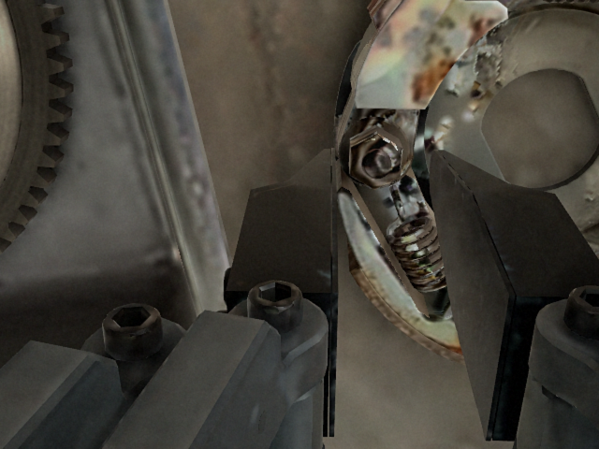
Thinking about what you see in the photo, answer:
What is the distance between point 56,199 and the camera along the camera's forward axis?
0.560 ft

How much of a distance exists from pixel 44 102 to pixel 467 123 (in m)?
0.09

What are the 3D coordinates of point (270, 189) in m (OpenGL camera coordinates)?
(-0.004, 0.005, -0.098)

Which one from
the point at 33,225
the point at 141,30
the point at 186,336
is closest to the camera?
the point at 186,336

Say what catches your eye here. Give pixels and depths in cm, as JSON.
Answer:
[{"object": "clutch nut", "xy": [373, 152], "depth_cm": 13.4}]

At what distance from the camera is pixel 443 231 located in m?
0.12

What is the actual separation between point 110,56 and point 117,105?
1.1 cm

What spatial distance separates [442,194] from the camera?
117 mm

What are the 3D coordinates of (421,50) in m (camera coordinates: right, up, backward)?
(0.022, 0.032, -0.130)

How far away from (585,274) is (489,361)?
0.01 metres

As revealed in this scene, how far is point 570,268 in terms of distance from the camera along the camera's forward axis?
78 millimetres

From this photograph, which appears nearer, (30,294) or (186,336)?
(186,336)

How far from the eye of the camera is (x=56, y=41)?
0.492 ft

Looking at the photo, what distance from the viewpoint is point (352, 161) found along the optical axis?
0.14 m

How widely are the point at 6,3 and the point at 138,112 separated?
0.113ft

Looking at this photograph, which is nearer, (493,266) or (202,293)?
(493,266)

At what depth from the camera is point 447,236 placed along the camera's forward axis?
0.364 ft

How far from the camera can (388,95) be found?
133mm
